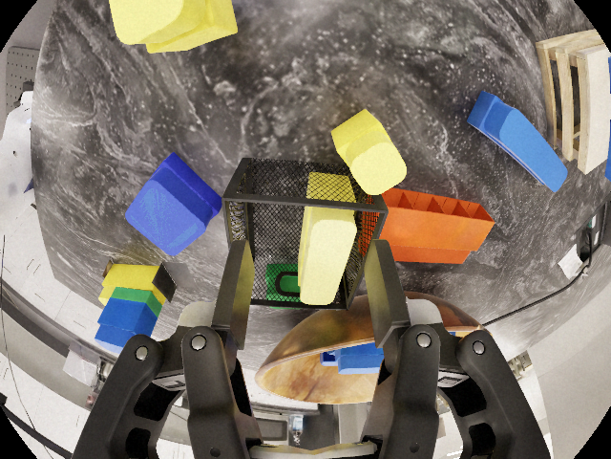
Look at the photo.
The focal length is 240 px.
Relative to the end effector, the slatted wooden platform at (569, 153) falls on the right.
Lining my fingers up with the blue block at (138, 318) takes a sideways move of 17.8 cm to the left.
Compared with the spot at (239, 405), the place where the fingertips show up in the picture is higher.
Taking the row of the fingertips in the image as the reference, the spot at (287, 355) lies below it.
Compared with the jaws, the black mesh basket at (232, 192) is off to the left.
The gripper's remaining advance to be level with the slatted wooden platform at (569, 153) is 6.9 cm.
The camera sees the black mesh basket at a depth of 13.8 cm.
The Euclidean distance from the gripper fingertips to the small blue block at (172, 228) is 13.2 cm.
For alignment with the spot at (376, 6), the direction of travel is right.
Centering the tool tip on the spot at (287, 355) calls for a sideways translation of 1.9 cm to the left.
